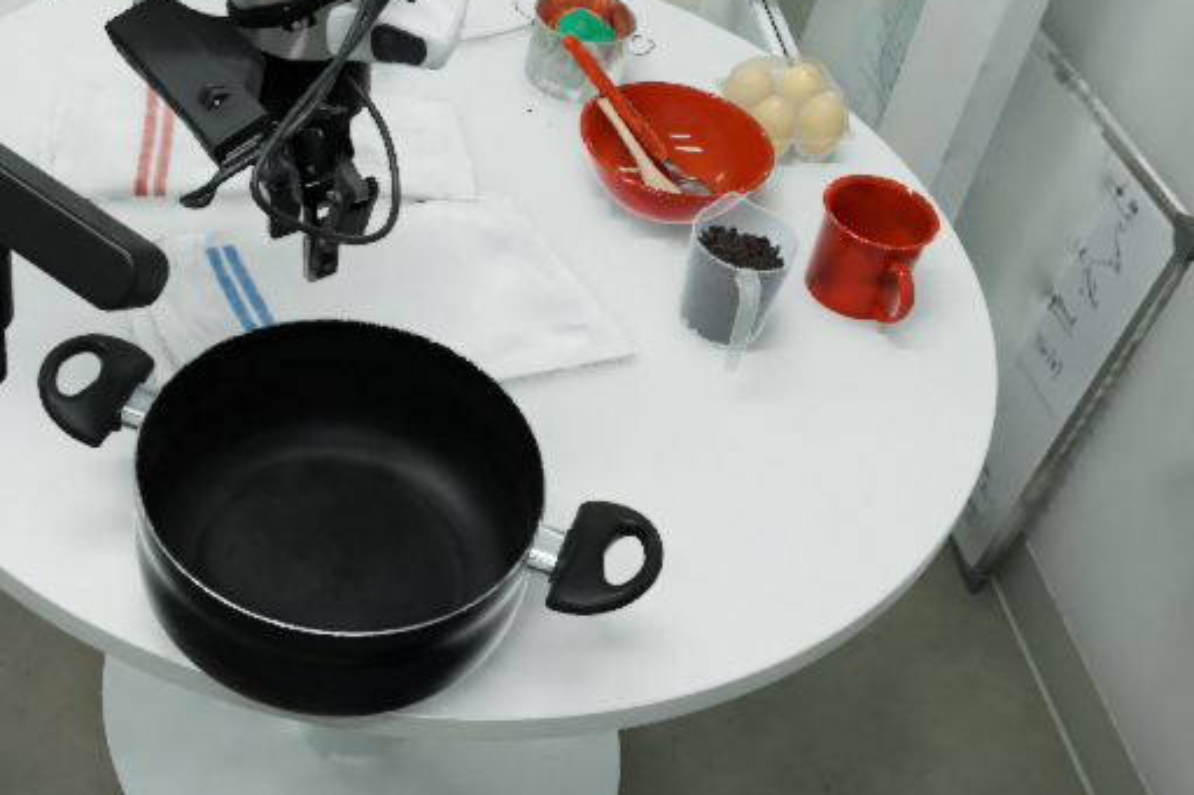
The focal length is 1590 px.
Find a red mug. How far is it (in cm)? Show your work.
Location: (889, 229)
Endpoints: (854, 318), (889, 179)
Apparent size = √((889 − 854)² + (318 − 179)²) = 143 px
Actual size ≈ 11.4 cm
Distance from the camera = focal length × actual size / apparent size = 1590 × 11.4 / 143 = 126.8 cm
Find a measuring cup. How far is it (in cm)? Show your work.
Location: (733, 304)
Endpoints: (697, 337), (760, 207)
Apparent size = √((760 − 697)² + (337 − 207)²) = 144 px
Actual size ≈ 10.9 cm
Distance from the camera = focal length × actual size / apparent size = 1590 × 10.9 / 144 = 120.4 cm
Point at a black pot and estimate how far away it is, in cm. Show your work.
Location: (301, 444)
Endpoints: (140, 575), (508, 391)
Apparent size = √((508 − 140)² + (575 − 391)²) = 411 px
Actual size ≈ 25.3 cm
Distance from the camera = focal length × actual size / apparent size = 1590 × 25.3 / 411 = 97.9 cm
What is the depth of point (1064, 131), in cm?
182.6
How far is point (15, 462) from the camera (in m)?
1.039
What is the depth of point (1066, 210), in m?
1.815
